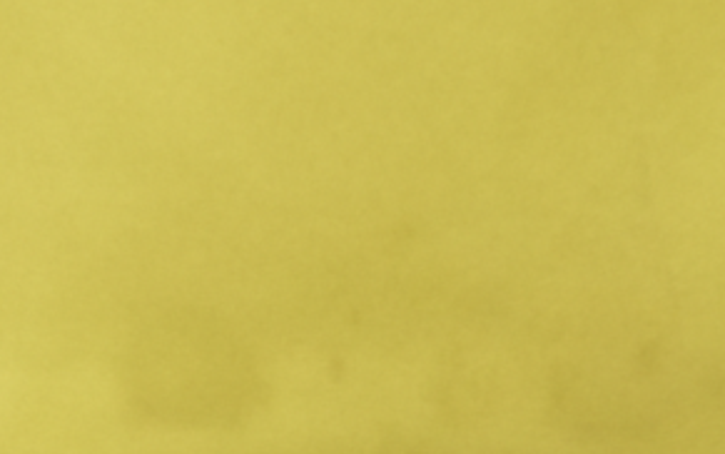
Could you estimate how far the spot at pixel (61, 325) is from the camera, in m? Answer: 0.099
Looking at this photo, what's the depth of the spot at pixel (245, 225), in m? Answer: 0.091
How far is the spot at pixel (464, 130) located from the spot at pixel (85, 155), in m? Answer: 0.045
Depth to the spot at pixel (93, 215), please. In m, please. Answer: 0.090
depth of the spot at pixel (464, 130)
In m, please. Answer: 0.086
